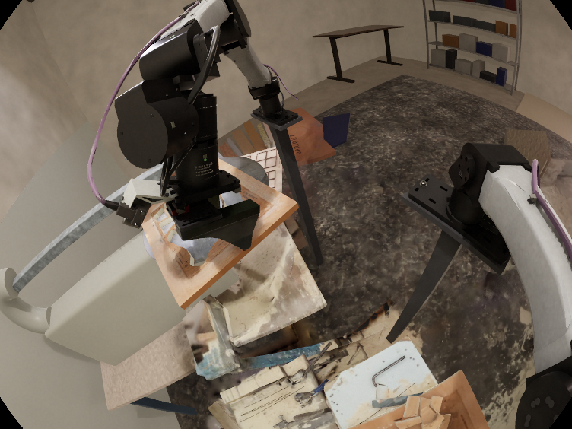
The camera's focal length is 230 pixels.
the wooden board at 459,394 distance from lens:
32.4 centimetres
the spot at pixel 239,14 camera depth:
31.2 centimetres
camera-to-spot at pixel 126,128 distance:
15.4 centimetres
